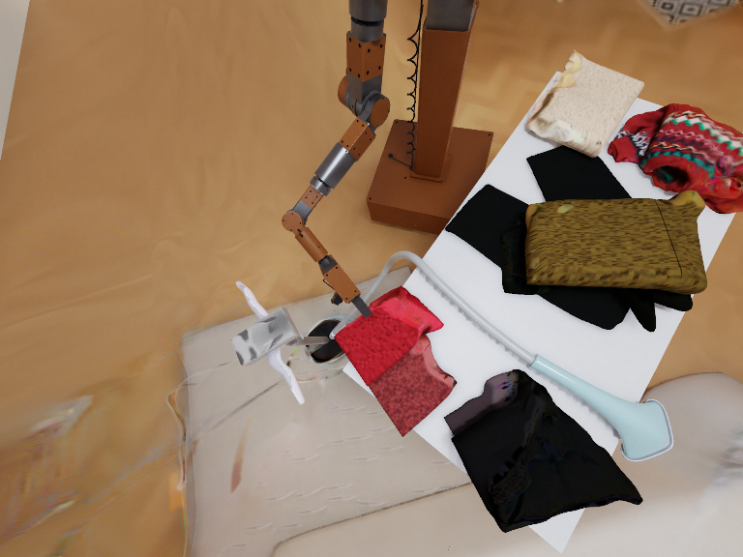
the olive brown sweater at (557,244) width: 206 mm.
